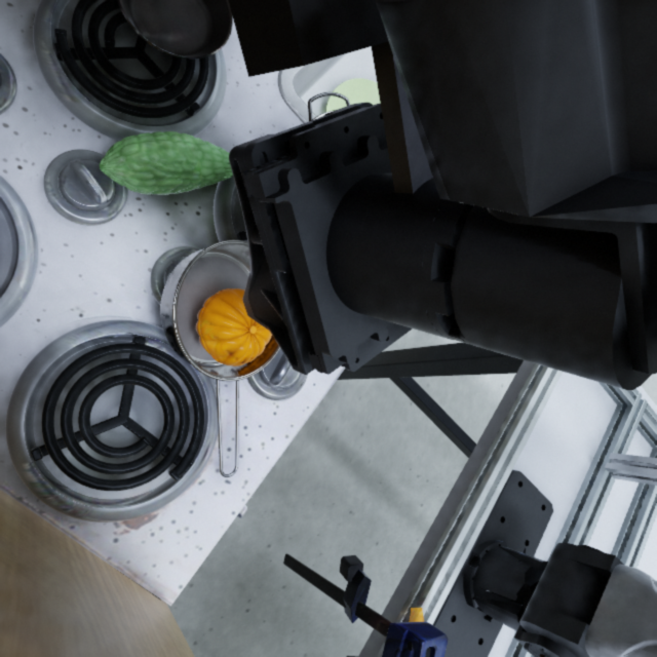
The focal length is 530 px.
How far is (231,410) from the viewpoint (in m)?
0.389

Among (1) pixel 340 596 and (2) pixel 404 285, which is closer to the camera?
(2) pixel 404 285

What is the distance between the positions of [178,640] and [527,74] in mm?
317

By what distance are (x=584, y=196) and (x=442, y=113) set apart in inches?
1.34

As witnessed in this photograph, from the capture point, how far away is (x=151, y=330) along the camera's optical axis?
1.178ft

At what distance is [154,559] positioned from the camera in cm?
35.5

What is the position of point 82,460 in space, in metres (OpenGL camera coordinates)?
(-0.150, -0.081, -0.325)

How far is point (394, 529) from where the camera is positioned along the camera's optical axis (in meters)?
1.147

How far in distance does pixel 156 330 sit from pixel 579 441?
0.464 metres

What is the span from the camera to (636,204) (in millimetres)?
101

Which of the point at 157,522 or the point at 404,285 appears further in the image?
the point at 157,522

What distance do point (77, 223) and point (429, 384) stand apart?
0.985m

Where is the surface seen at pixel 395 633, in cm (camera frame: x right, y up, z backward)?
(5.2, -23.7, -41.3)

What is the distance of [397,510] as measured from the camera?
115.6 cm

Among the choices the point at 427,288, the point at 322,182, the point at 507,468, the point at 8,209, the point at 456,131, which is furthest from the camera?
the point at 507,468

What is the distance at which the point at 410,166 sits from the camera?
17.3 centimetres

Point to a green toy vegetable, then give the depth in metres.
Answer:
[128, 168], 0.341 metres

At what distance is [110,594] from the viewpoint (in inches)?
10.94
